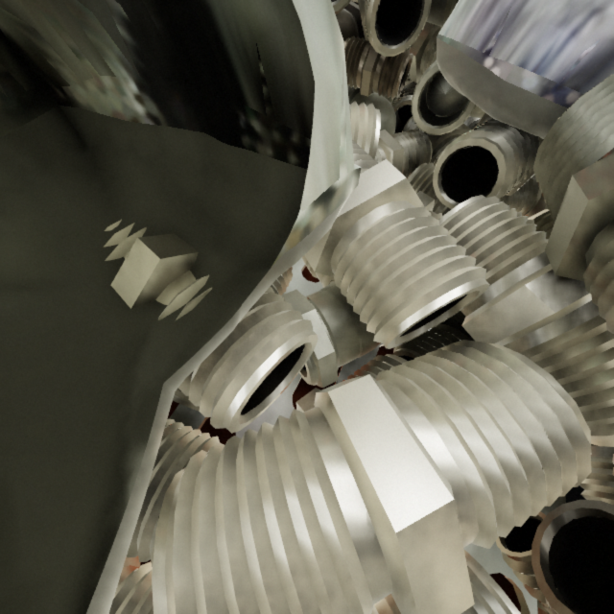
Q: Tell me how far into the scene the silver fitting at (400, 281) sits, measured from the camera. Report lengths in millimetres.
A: 32 millimeters
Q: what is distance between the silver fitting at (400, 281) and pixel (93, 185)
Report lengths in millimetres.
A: 47 millimeters
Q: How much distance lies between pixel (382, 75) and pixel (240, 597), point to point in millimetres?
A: 138 millimeters
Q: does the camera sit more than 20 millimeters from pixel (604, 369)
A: yes
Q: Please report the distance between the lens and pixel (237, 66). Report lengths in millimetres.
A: 20 millimeters
